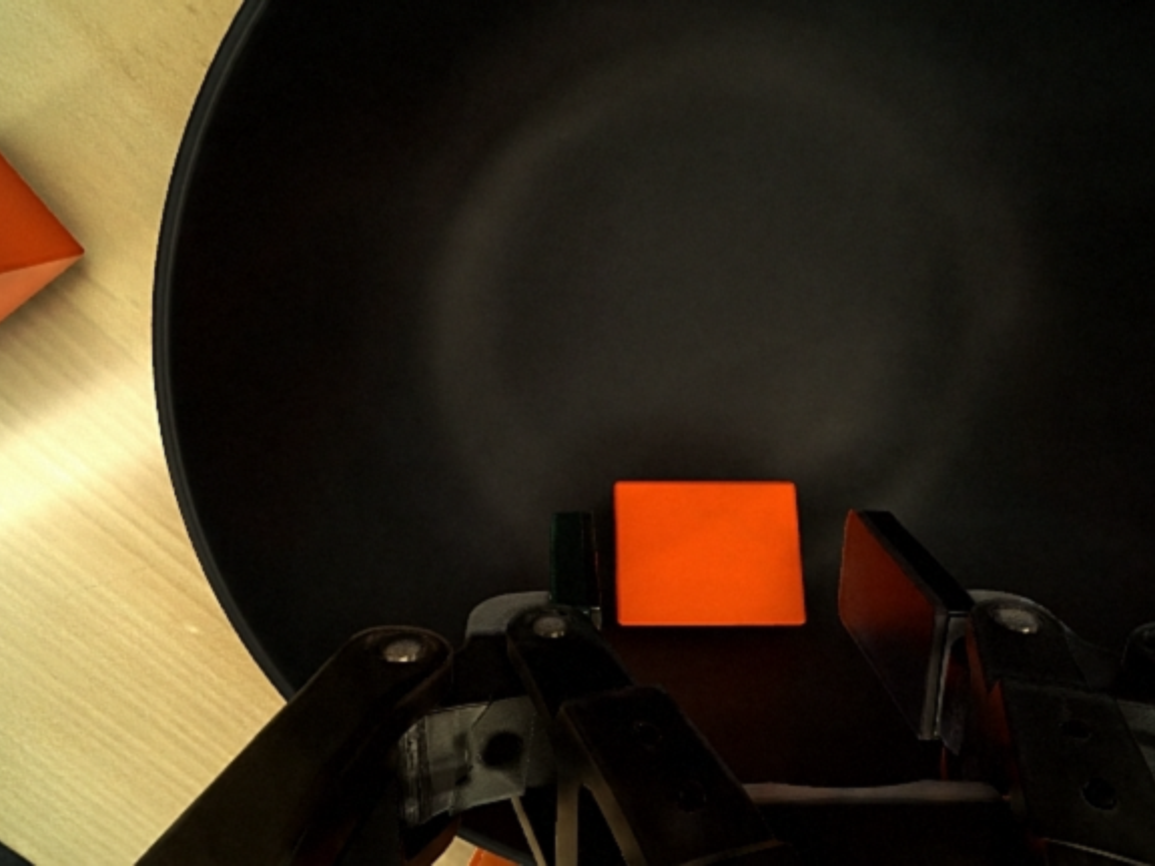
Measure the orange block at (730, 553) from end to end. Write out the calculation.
Actual size: about 3.6 cm
Edges: (615, 553), (799, 553)
Size in pixels = 799 - 615 = 184 px
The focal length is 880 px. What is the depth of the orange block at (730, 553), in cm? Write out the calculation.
Distance = focal length * actual size / size in pixels = 880 * 3.6 / 184 = 17.2 cm
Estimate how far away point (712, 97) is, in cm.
16.5
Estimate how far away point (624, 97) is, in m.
0.164
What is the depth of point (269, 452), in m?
0.142
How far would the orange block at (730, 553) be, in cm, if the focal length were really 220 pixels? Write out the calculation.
Distance = focal length * actual size / size in pixels = 220 * 3.6 / 184 = 4.3 cm
